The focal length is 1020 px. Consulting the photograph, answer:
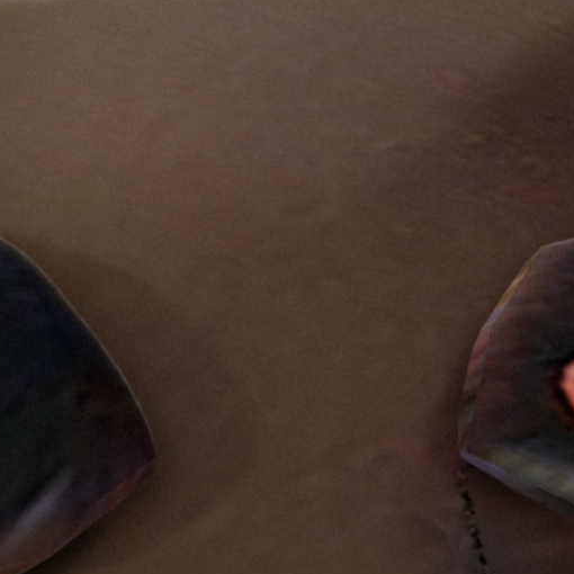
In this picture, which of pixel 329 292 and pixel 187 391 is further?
pixel 329 292

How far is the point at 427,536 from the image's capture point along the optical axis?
25.6 cm

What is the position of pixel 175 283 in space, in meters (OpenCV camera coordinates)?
(-0.036, -0.001, 0.322)

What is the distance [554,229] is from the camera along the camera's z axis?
348 millimetres

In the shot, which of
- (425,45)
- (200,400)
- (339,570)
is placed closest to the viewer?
(339,570)

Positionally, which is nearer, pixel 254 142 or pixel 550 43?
pixel 254 142

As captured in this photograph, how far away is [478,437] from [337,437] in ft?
0.154

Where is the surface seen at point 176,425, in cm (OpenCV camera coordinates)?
(-3.1, 3.8, 27.9)

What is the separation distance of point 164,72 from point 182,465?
20.0 centimetres

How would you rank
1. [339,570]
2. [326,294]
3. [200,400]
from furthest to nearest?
[326,294]
[200,400]
[339,570]

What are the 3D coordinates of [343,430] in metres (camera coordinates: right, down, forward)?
(0.016, 0.040, 0.280)

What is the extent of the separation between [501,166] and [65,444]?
20.7cm

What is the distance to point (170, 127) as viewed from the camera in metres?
0.386

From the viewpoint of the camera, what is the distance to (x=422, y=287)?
324 mm

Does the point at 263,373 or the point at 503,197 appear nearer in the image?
the point at 263,373

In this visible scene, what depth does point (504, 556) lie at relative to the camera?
0.252m

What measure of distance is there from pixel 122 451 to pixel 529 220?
0.177 m

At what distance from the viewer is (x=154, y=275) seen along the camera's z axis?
325 mm

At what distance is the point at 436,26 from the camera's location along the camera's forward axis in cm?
45.0

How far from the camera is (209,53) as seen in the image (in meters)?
0.428

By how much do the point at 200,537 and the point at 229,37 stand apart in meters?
0.251

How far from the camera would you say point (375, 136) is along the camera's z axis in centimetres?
38.6

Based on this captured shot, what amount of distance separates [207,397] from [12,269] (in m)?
0.064
